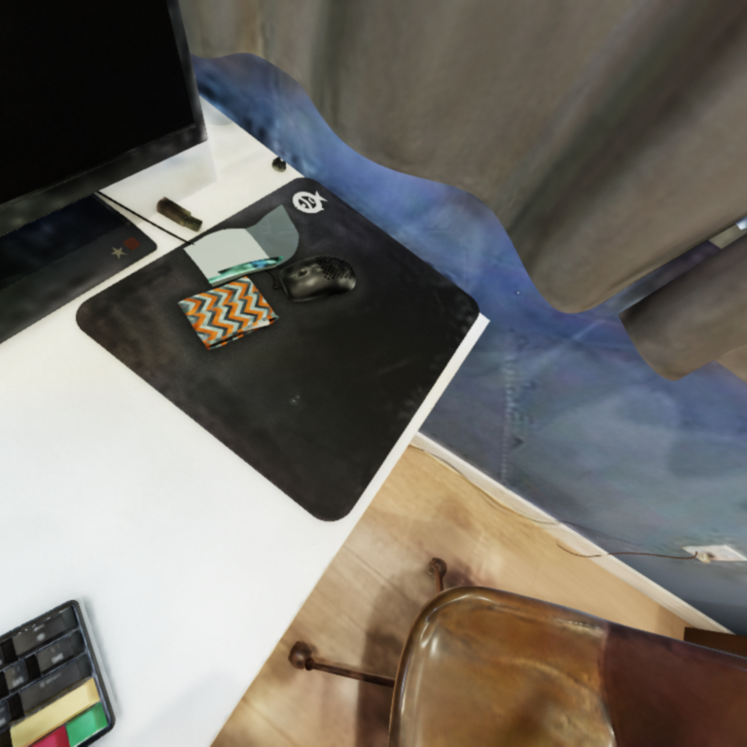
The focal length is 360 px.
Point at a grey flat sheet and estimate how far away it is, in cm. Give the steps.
Location: (270, 236)
Opposite edges: (199, 268), (295, 228)
Span in the image = √((295 - 199)² + (268 - 228)²) = 104 px
True span ≈ 14.8 cm
Depth = focal length · true span / span in the image = 360 · 14.8 / 104 = 51.2 cm
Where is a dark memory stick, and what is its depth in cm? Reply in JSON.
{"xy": [164, 208], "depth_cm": 51.7}
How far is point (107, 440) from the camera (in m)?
0.38
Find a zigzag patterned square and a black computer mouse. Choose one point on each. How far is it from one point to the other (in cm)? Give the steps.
Zigzag patterned square: at (227, 312), depth ≈ 47.1 cm
Black computer mouse: at (311, 285), depth ≈ 51.6 cm
Offset in the image plane ≈ 11.3 cm
Depth offset = 51.6 - 47.1 = 4.5 cm
Total distance = √(offset in the image plane² + depth offset²) = √(11.3² + 4.5²) = 12.2 cm
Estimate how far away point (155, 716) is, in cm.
30.5
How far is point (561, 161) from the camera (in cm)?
43.7
